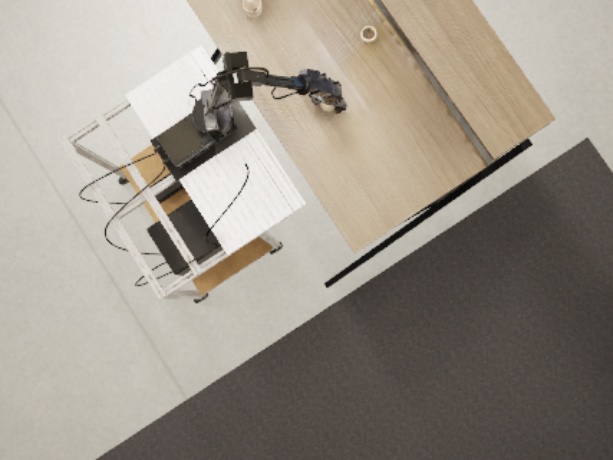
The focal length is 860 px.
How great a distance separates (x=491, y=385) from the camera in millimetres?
2833

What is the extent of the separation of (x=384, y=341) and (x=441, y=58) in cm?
111.4

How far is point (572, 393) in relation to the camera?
111.03 inches

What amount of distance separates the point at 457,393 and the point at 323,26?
4.280ft

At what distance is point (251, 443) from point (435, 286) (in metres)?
0.802

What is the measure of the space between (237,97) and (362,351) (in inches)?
50.41

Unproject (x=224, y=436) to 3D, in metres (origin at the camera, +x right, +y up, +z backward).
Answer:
(-0.273, -0.686, -2.858)

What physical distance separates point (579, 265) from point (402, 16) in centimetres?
119.8

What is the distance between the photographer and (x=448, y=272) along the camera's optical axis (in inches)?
112.93

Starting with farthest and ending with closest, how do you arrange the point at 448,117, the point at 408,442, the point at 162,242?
1. the point at 408,442
2. the point at 162,242
3. the point at 448,117

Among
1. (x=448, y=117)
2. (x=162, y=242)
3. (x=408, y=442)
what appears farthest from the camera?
(x=408, y=442)

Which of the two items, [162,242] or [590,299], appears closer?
[162,242]

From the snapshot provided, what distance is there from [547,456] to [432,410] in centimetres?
39.4

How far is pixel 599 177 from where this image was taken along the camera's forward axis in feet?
9.422

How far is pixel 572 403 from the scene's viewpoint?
281.8cm

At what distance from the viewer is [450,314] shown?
2857 mm

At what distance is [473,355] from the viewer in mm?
2843

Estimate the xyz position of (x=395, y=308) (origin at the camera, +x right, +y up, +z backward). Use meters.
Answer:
(0.296, -0.260, -2.867)

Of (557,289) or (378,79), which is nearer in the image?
(378,79)

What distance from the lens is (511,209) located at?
2.876 meters

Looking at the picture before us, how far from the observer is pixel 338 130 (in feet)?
7.219

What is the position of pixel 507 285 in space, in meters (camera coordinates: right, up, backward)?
(0.664, -0.183, -2.857)

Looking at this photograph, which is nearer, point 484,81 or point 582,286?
point 484,81
